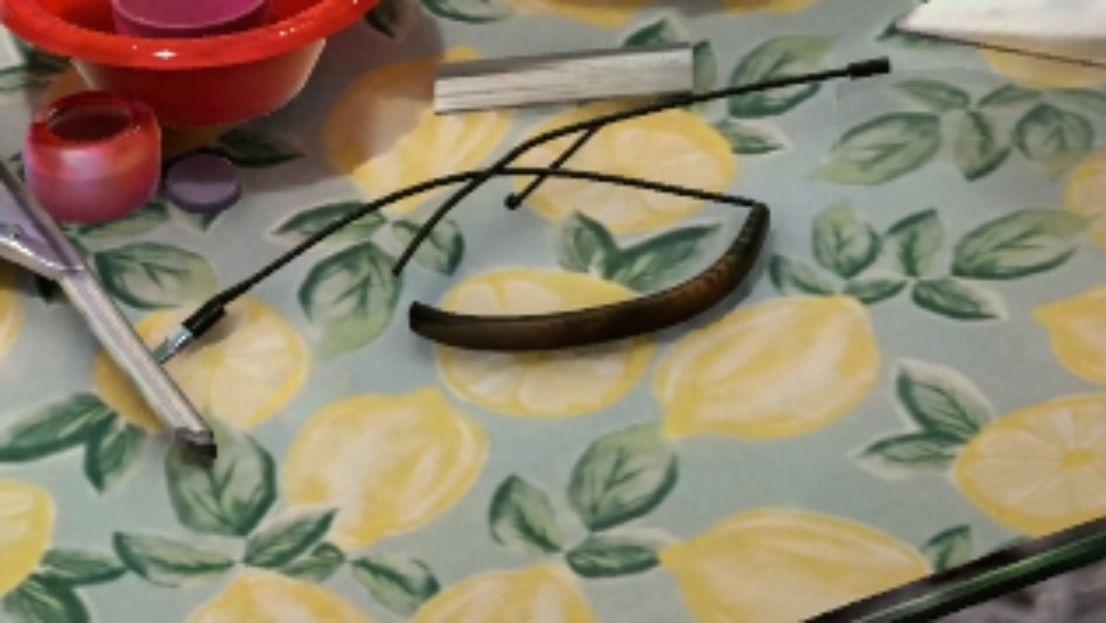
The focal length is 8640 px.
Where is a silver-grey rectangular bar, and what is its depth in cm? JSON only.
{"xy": [456, 85], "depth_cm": 314.5}
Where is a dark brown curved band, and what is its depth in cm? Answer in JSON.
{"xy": [649, 313], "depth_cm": 301.3}
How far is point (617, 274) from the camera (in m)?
3.05
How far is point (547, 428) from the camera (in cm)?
298.6
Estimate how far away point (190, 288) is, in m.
3.07
